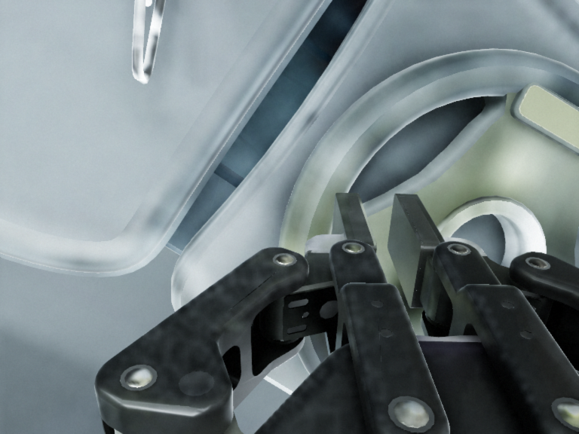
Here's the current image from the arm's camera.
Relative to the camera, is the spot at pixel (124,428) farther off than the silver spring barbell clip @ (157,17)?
No.
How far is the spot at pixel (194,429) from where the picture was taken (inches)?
3.3 inches.
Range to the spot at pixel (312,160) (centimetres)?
22.7 centimetres.
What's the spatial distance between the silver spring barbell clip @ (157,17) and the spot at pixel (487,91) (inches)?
5.9 inches.
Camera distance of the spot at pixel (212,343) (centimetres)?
9.6 centimetres.
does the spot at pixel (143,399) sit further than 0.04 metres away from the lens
Yes.
